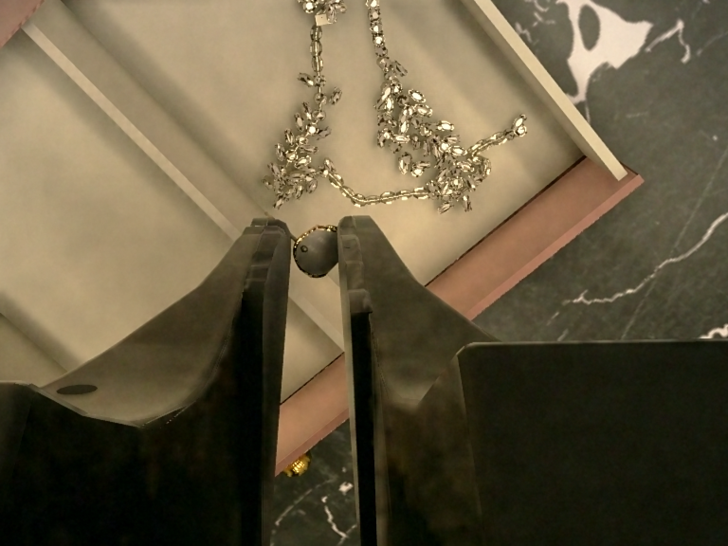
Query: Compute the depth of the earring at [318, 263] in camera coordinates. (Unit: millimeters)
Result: 145 mm
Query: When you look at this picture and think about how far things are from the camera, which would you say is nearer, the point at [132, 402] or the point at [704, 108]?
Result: the point at [132, 402]
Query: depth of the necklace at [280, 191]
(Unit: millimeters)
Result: 202 mm
